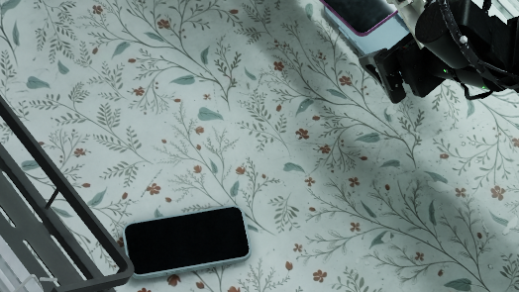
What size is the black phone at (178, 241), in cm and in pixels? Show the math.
True span ~ 14.6 cm
Edges: (126, 250), (245, 230)
Span in pixels = sqrt((245 - 126)**2 + (250 - 230)**2) = 121 px
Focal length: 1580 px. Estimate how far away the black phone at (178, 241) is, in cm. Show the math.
Distance = focal length * true span / span in pixels = 1580 * 14.6 / 121 = 190.6 cm
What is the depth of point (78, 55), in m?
2.053
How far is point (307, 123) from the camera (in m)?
2.011
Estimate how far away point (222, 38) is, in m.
2.066
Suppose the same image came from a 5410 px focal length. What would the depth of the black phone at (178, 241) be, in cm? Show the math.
Distance = focal length * true span / span in pixels = 5410 * 14.6 / 121 = 652.8 cm
